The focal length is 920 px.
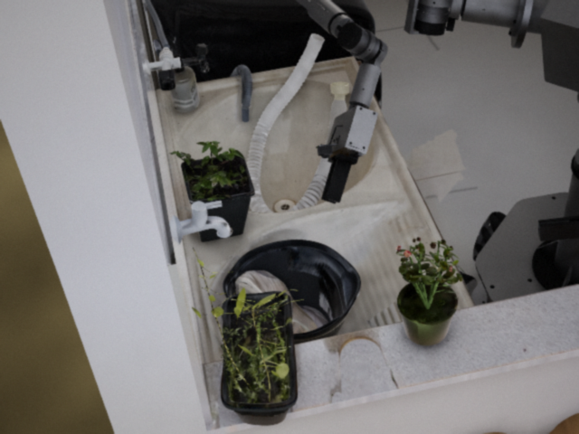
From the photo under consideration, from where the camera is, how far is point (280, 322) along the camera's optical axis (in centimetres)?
152.1

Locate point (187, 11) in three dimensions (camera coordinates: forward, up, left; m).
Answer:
(2.449, 0.551, 0.272)

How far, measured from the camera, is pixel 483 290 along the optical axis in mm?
2764

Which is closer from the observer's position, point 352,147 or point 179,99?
point 352,147

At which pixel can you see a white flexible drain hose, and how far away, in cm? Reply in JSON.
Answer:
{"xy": [253, 170], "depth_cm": 241.1}

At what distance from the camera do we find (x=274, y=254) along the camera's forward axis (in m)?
1.94

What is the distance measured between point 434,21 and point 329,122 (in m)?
0.45

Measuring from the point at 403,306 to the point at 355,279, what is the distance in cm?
35.4

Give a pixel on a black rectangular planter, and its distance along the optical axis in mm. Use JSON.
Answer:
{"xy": [251, 326], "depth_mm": 1463}

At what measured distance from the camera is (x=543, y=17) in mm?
1917

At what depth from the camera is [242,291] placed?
1.32 m

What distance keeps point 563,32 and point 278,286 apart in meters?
0.81

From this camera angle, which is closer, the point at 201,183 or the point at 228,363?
the point at 228,363

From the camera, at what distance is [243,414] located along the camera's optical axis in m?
1.40

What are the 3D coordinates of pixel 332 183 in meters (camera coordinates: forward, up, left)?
(1.730, 0.064, -0.081)

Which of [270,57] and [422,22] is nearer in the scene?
[422,22]

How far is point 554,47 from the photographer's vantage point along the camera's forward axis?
1.99 metres

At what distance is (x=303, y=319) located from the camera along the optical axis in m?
1.96

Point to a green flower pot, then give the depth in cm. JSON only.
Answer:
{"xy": [431, 299], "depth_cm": 150.9}

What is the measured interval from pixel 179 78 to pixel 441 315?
3.619 feet

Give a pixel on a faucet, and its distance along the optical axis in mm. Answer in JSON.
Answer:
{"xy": [222, 230], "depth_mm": 1682}

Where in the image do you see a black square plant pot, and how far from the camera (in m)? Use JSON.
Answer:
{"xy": [237, 194], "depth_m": 1.943}

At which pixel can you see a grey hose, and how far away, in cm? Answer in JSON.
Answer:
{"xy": [158, 25], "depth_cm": 231.7}
